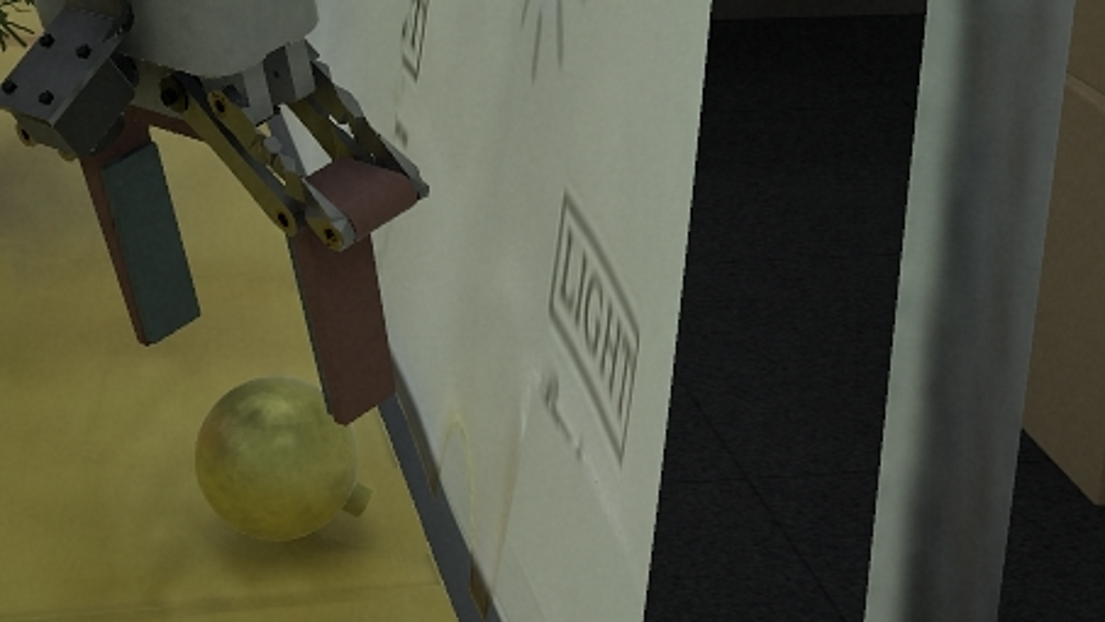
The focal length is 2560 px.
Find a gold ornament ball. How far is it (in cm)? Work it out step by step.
Pixel: (298, 484)
Endpoints: (197, 481), (356, 435)
Apparent span = sqrt((356 - 197)**2 + (481 - 435)**2) = 166 px
Actual span ~ 4.8 cm
Depth = focal length * actual span / apparent span = 2560 * 4.8 / 166 = 74.0 cm
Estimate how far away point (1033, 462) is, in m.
2.595
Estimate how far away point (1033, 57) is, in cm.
42.2
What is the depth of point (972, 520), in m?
0.457
